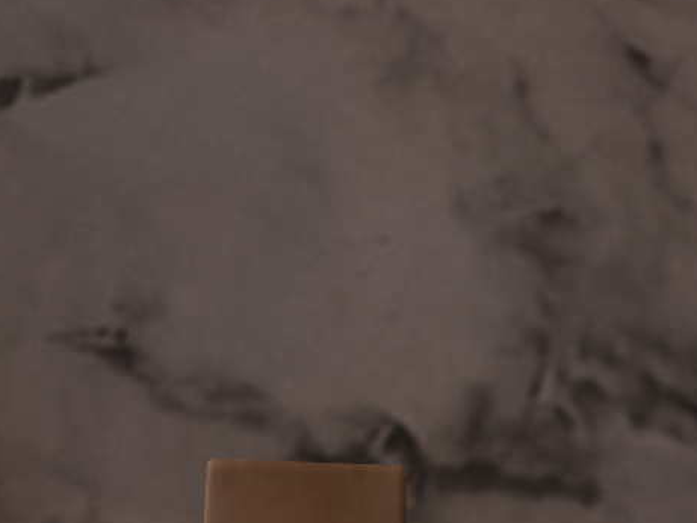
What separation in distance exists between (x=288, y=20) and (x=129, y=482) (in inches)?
4.02

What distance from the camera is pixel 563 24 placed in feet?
0.881

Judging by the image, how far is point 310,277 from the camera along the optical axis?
0.810 feet

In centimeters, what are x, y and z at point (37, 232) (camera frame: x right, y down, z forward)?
(-6.2, -0.6, 24.8)

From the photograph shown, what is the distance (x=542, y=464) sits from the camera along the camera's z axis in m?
0.237

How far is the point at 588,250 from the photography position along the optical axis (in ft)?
0.825

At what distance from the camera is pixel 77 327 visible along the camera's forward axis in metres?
0.241

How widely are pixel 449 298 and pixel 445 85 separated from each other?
1.83 inches

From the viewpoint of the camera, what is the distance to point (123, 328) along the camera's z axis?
24.2cm

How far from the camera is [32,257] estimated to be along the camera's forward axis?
246mm

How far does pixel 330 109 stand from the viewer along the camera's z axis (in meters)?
0.259

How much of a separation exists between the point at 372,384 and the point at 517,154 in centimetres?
5.7

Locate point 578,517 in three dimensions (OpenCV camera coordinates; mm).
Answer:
(41, 46, 234)

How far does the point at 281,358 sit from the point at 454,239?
0.042 meters

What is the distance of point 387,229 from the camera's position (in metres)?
0.251

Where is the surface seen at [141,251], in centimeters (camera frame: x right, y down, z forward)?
(-4.1, -0.2, 24.7)

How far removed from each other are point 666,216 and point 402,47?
0.209 feet

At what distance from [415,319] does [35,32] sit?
3.97 inches
